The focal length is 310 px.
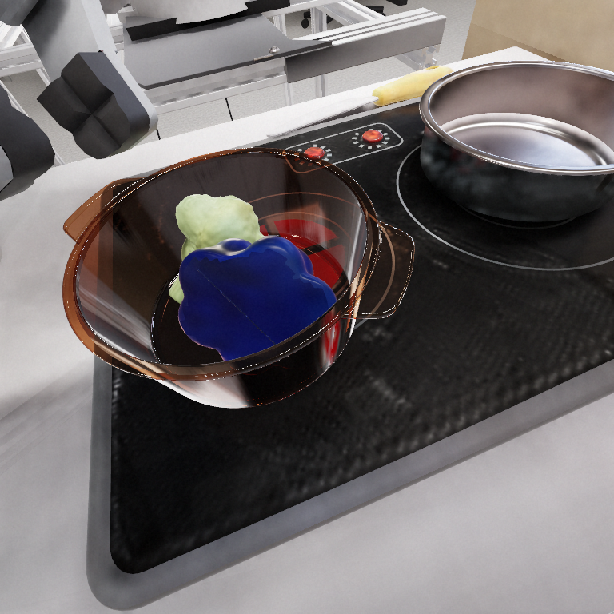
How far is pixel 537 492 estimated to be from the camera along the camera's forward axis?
0.272ft

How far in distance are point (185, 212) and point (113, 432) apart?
7.5 cm

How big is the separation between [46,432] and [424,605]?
0.403 ft

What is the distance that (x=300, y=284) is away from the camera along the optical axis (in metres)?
0.082

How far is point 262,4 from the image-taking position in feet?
1.062

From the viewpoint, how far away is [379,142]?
178 mm

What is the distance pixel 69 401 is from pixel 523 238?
0.186 m

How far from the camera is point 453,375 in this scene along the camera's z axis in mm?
98

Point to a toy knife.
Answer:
(399, 87)

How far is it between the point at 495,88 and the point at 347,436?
193 mm

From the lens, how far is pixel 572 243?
124 mm

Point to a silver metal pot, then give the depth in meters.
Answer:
(563, 119), 0.162 meters

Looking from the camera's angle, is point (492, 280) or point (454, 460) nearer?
point (454, 460)

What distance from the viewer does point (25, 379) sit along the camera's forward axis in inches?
4.56

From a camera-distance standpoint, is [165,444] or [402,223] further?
[402,223]

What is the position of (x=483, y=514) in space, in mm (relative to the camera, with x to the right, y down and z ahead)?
(47, 55, 81)

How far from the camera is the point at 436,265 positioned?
0.406 ft

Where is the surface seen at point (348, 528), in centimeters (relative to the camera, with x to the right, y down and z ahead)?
(1.1, 5.9, 8.2)

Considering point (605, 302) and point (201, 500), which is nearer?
point (201, 500)
